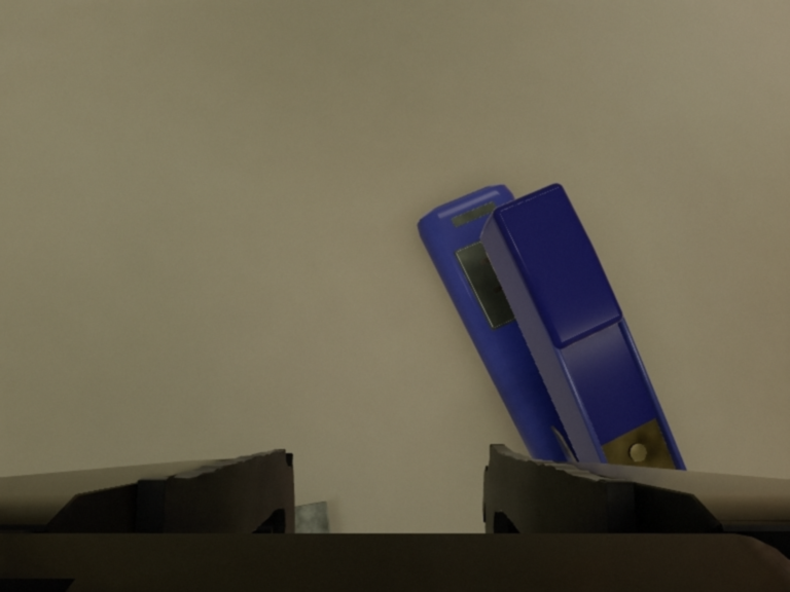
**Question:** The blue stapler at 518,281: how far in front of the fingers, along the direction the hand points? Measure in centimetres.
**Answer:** Roughly 6.3 cm

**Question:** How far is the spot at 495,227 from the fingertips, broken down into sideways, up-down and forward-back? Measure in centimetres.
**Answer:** Right: 2.8 cm, up: 4.1 cm, forward: 6.6 cm

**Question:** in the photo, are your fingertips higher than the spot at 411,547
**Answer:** Yes

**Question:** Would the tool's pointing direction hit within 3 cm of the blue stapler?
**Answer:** No

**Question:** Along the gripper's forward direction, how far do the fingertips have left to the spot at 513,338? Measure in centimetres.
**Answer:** Roughly 9.3 cm

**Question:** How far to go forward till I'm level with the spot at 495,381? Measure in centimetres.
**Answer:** Roughly 9.4 cm

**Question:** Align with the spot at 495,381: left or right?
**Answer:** Right

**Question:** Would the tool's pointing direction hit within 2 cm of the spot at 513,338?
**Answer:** No

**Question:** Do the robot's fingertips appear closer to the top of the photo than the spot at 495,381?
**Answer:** No

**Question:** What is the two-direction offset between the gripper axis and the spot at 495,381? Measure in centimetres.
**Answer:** Right: 3.3 cm, down: 1.1 cm

